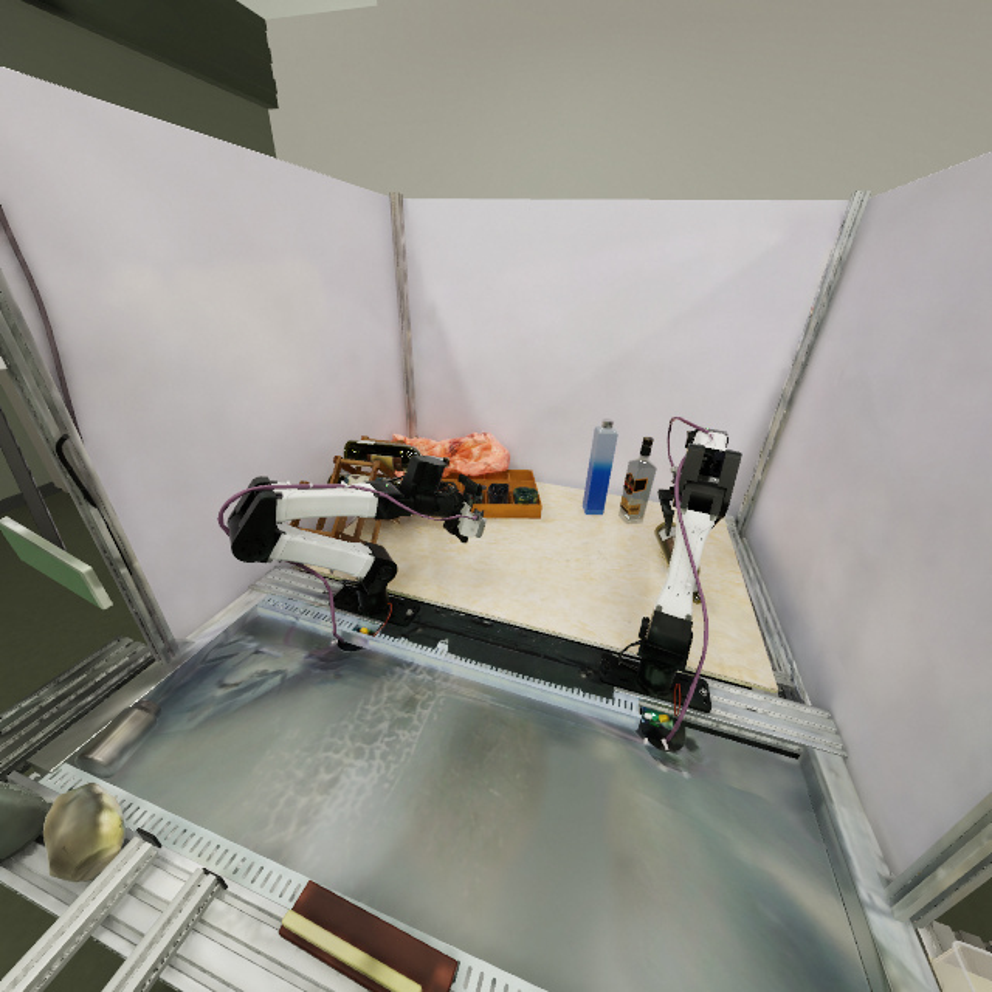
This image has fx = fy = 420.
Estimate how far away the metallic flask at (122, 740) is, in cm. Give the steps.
Physical size ≈ 6.0 cm
Endpoints: (107, 725), (134, 752)
Size in the image = √((134 − 107)² + (752 − 725)²) = 38 px
Distance from the camera = focal length × physical size / size in the image = 420 × 6.0 / 38 = 66.3 cm
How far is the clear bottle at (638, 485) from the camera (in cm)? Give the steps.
Physical size ≈ 25.0 cm
Endpoints: (631, 523), (646, 446)
Size in the image = √((646 − 631)² + (523 − 446)²) = 78 px
Distance from the camera = focal length × physical size / size in the image = 420 × 25.0 / 78 = 134.6 cm
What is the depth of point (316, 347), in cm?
107.7
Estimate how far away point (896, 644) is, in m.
0.632
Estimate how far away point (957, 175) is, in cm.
68.4
